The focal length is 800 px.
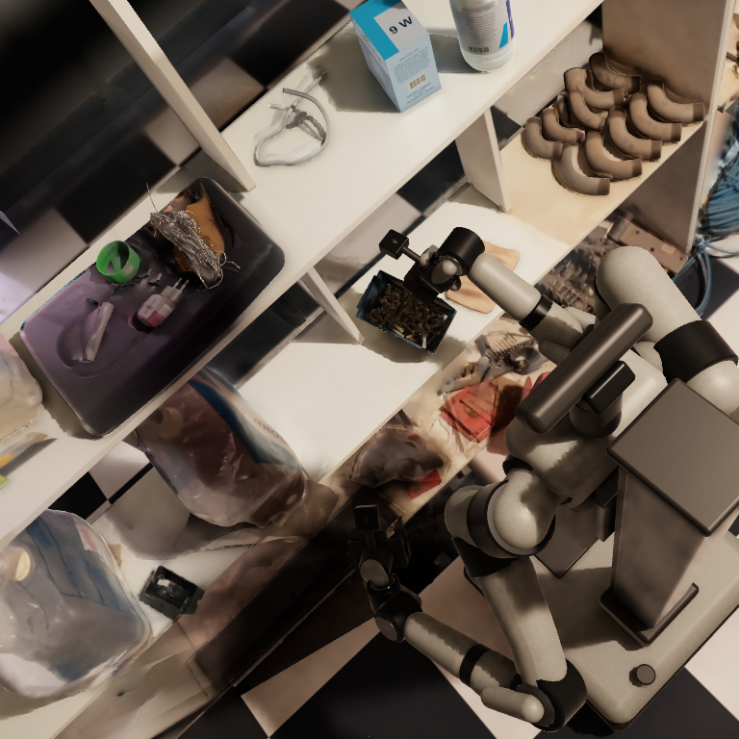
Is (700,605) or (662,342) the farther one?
(700,605)

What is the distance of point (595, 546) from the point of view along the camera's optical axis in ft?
5.803

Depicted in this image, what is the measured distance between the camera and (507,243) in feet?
5.427

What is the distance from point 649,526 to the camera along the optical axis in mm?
940

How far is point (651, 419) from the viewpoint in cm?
81.6

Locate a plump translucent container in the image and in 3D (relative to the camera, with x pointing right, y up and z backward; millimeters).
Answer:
[242,466], at (-207, -158, -1303)

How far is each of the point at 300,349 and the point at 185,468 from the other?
451 millimetres

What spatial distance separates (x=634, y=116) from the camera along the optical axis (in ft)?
5.408

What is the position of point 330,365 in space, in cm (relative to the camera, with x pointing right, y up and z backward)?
(-8.1, 0.9, -164.9)

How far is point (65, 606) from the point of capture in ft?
4.288

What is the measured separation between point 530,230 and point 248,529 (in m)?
0.830

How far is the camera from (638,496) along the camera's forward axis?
0.873m

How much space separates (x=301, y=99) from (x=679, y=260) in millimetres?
1317

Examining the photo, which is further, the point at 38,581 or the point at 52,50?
the point at 52,50

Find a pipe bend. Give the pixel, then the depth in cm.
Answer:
(572, 176), 164.4 cm

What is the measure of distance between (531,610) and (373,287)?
0.744 meters

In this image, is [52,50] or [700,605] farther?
[52,50]

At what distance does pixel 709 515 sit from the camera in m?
0.766

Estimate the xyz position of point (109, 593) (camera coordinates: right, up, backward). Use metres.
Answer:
(-0.473, -0.406, -1.447)
